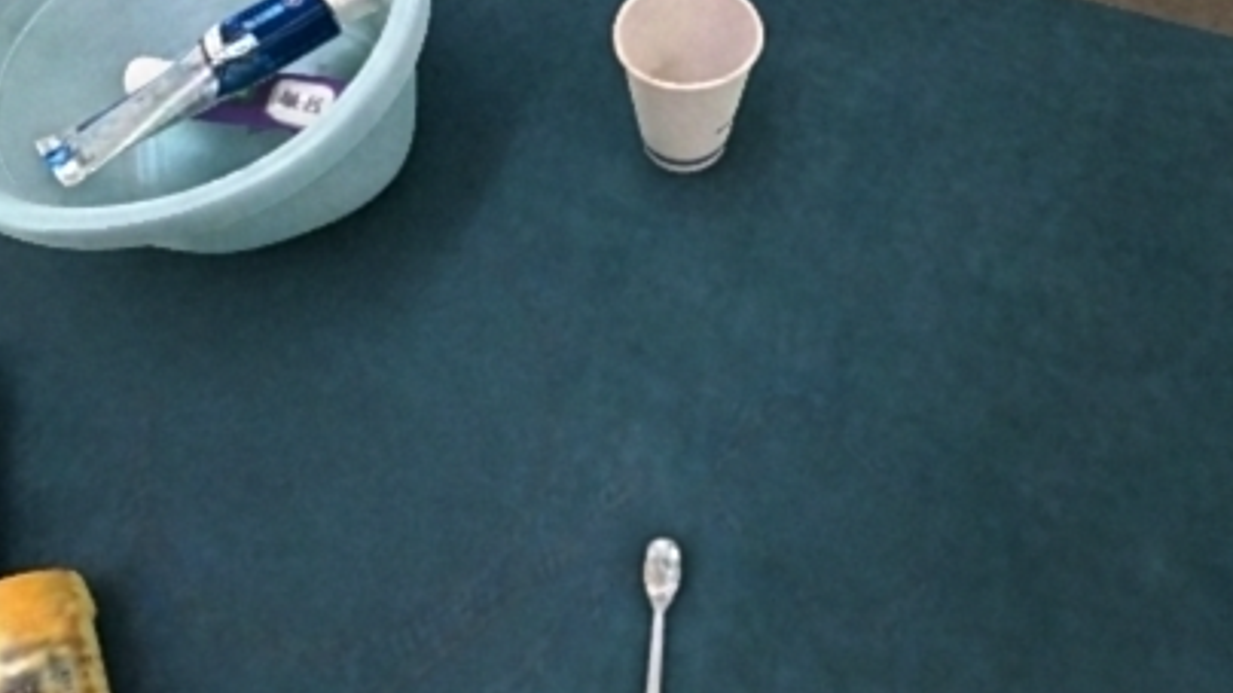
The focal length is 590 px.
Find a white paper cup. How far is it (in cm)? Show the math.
Position in the image: (694, 93)
Opposite edges: (613, 45), (741, 94)
Apparent span = √((741 − 613)² + (94 − 45)²) = 137 px
Real span ≈ 7.0 cm
Depth = focal length × real span ÷ apparent span = 590 × 7.0 ÷ 137 = 30.1 cm
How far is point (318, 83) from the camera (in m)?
0.362
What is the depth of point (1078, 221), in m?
0.351
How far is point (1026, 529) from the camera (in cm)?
29.1
